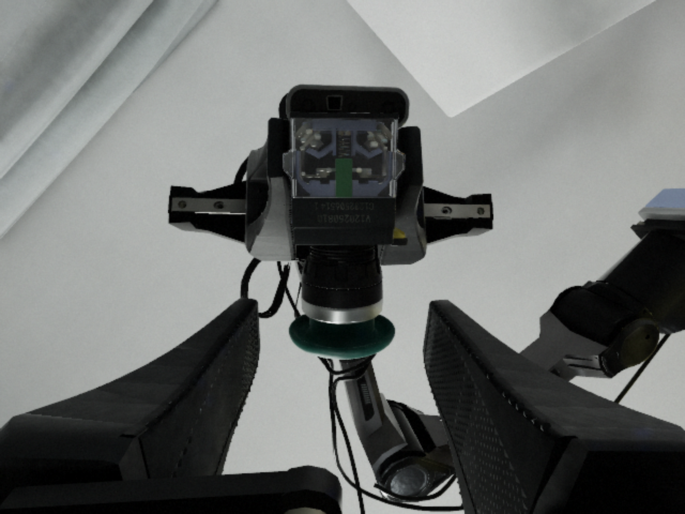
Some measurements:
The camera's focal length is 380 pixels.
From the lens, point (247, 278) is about 23 centimetres away.
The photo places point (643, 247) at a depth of 43 centimetres.
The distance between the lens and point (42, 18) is 48 centimetres.
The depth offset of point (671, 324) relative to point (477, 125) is -35 centimetres.
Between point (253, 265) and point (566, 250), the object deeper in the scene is point (566, 250).
